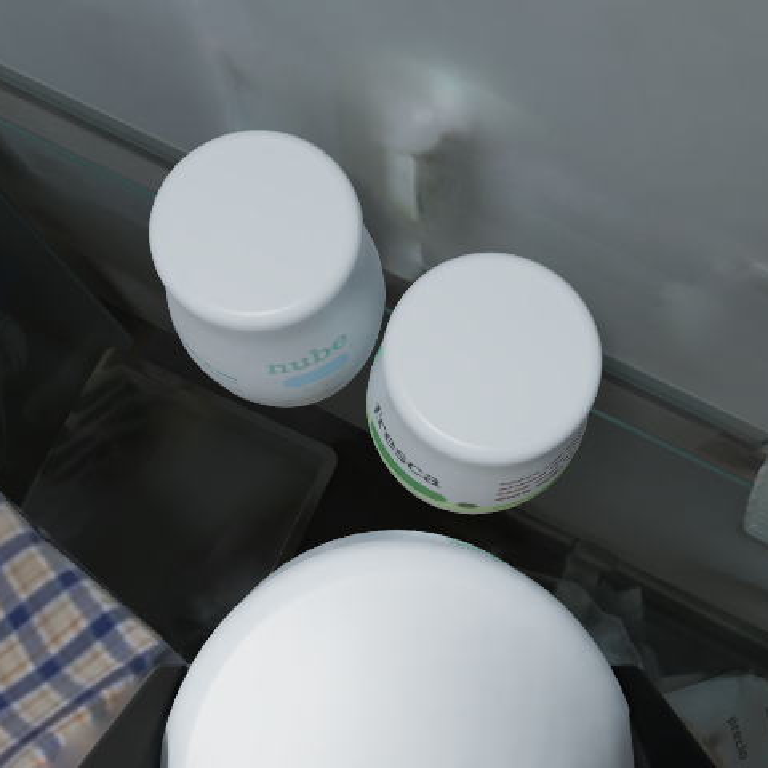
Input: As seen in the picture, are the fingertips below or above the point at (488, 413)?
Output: below
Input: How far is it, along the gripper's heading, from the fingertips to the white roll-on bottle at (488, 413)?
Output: 92 millimeters
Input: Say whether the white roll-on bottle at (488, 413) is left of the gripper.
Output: no
